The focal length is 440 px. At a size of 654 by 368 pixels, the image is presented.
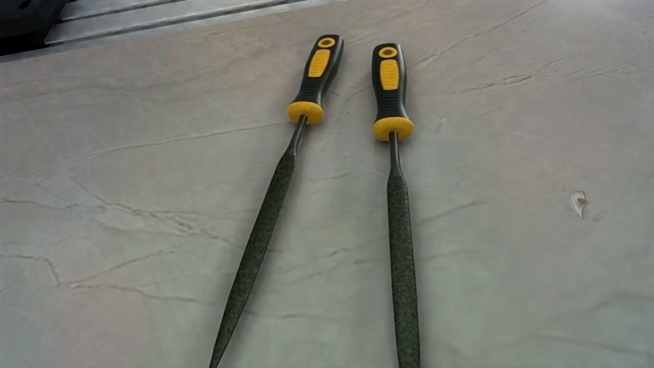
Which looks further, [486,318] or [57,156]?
[57,156]

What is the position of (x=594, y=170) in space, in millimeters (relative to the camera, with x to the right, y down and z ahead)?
(99, -5, 162)

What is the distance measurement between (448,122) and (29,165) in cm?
19.5

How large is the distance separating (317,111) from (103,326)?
11.5cm

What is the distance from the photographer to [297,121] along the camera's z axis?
191 millimetres

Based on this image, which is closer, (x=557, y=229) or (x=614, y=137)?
(x=557, y=229)

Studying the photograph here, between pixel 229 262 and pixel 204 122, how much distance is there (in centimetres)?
8.2

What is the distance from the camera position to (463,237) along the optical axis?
0.152m

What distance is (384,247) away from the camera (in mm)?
153

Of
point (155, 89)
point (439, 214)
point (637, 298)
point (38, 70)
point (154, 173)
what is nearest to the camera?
point (637, 298)

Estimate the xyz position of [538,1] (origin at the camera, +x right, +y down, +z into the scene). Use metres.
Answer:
(0.115, -0.099, 0.237)

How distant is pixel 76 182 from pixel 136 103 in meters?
0.053

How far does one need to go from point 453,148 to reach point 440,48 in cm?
7.1

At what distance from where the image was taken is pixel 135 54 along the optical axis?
0.846 ft

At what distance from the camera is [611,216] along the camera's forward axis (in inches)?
5.88

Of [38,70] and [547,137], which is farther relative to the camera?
[38,70]

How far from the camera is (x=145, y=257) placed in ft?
0.539

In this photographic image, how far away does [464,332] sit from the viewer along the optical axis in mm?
131

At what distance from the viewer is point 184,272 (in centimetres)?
15.8

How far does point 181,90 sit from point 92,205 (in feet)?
0.251

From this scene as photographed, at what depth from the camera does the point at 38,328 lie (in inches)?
5.95

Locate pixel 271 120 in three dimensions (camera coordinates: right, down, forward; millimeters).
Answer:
(-26, -30, 204)

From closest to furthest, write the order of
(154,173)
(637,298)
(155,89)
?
(637,298) → (154,173) → (155,89)
